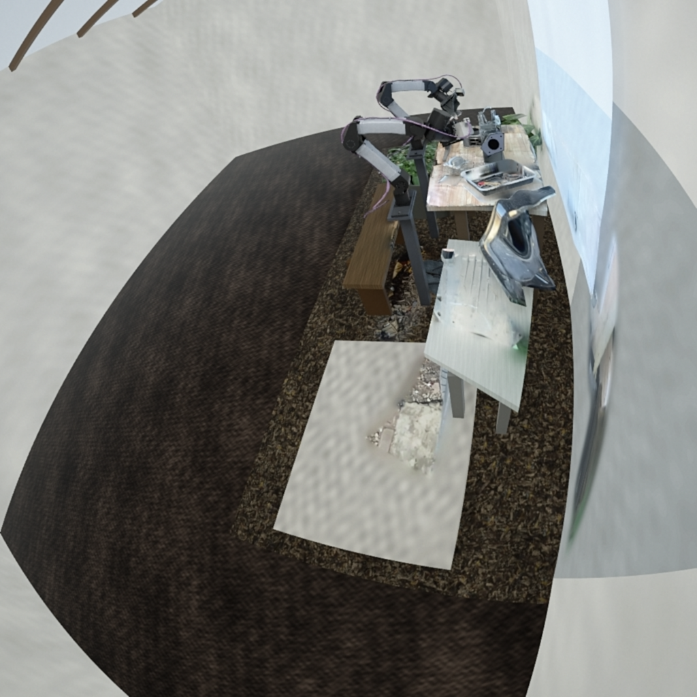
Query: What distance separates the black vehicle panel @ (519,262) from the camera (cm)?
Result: ~114.4 cm
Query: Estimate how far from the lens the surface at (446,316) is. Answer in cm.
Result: ~121.0 cm
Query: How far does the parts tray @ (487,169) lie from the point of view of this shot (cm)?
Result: ~138.3 cm
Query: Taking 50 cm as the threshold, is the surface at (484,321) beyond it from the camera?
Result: yes
